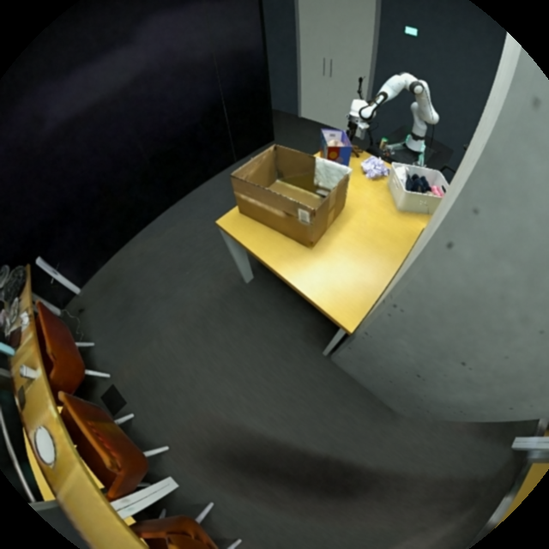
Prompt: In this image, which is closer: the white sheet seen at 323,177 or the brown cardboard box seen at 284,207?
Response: the brown cardboard box

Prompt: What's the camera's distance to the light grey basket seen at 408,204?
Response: 45.1 in

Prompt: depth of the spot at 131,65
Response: 42.5 in

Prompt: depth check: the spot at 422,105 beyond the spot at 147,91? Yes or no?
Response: no

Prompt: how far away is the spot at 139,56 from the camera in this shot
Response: 41.7 in

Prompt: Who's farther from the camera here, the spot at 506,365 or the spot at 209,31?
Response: the spot at 209,31

